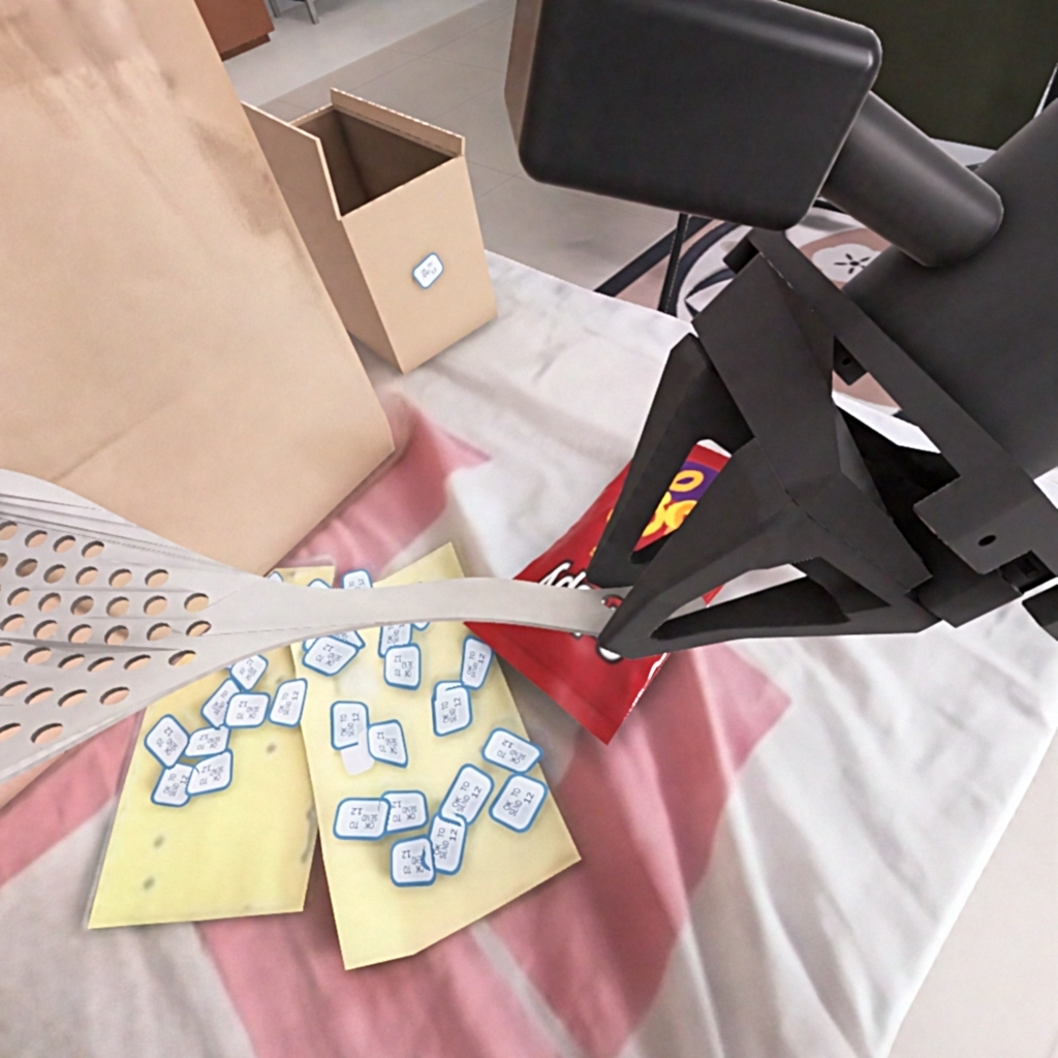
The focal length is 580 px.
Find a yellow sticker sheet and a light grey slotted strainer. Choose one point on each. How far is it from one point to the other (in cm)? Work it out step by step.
Yellow sticker sheet: pixel (401, 830), depth ~ 29.5 cm
Light grey slotted strainer: pixel (257, 605), depth ~ 17.5 cm
Difference across the image ~ 13.0 cm
Depth difference = 29.5 - 17.5 = 12.0 cm
Total distance = sqrt(difference across the image**2 + depth difference**2) = sqrt(13.0**2 + 12.0**2) = 17.7 cm
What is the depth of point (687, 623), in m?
0.16
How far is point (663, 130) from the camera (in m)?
0.07
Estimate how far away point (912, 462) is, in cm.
14.8
